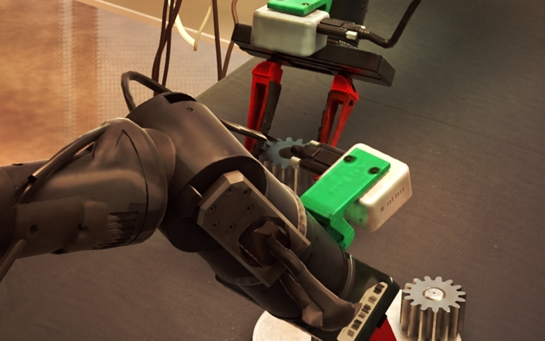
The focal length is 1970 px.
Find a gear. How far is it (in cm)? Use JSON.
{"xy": [430, 319], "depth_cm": 128.6}
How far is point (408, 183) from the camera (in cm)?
116.6
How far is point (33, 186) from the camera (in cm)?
93.1
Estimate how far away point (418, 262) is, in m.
1.387
